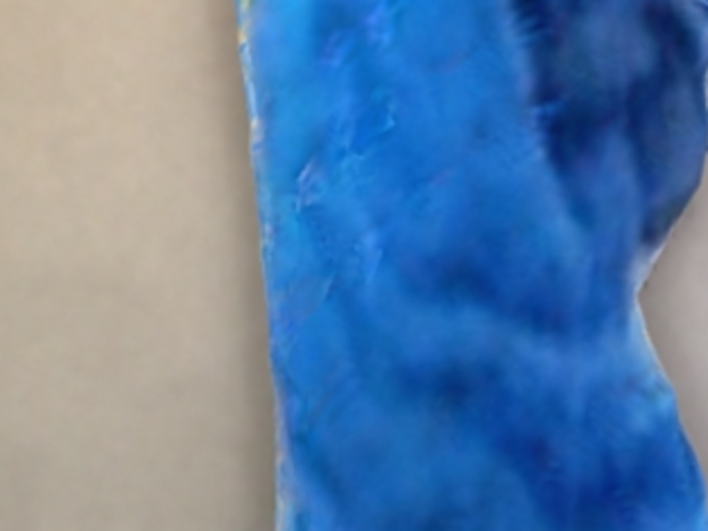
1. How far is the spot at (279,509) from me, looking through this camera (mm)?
150 mm
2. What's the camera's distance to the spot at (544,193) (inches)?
5.3 in
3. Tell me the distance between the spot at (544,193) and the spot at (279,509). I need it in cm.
6.9 cm
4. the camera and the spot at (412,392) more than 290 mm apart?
nope
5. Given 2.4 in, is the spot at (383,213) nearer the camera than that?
nope
